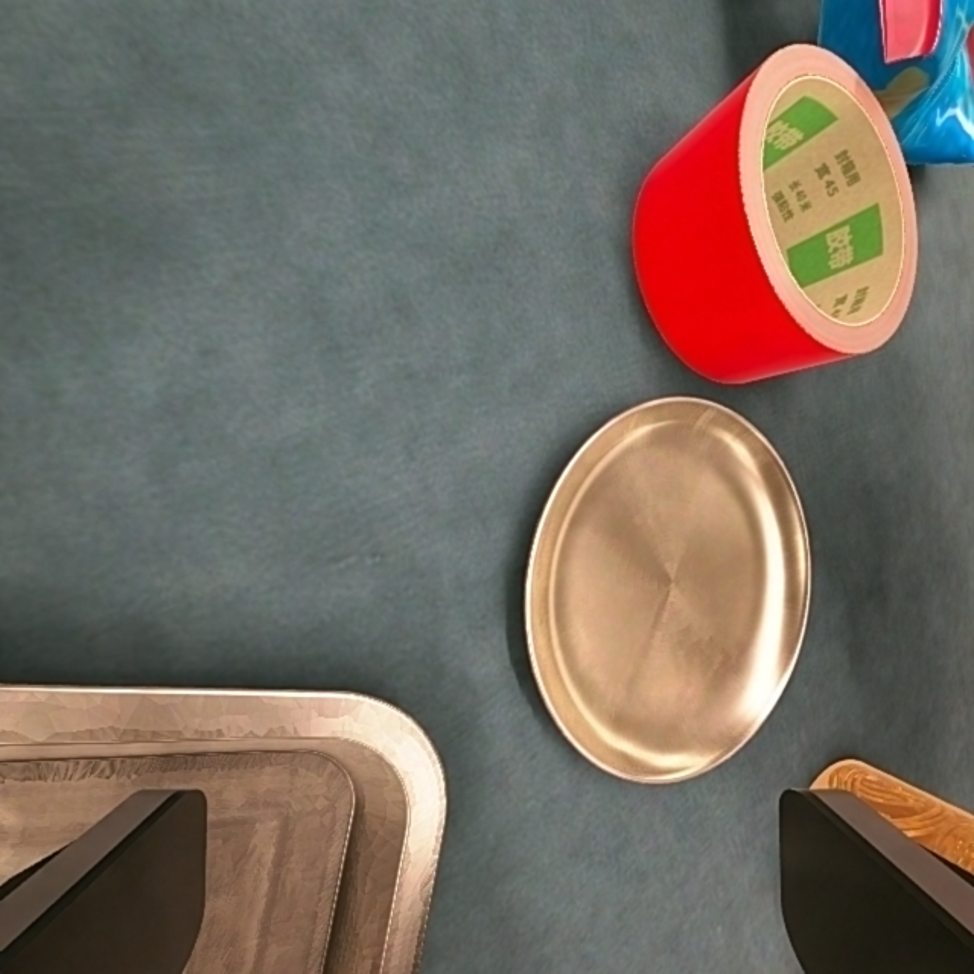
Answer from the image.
Report the depth value at the red tape roll. Answer in cm.
Answer: around 18.1 centimetres
What move in the plane normal to the approach direction makes the tool tip face the red tape roll head-on? Answer in cm.
Answer: 12.4 centimetres right, then 18.2 centimetres up
Measure the gap from the fingertips to the round metal plate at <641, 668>. Answer in cm.
Answer: around 11.7 centimetres
Estimate the left/right move needed to align the gripper with the point at <99, 712>. Answer in cm.
Answer: 7.9 centimetres left
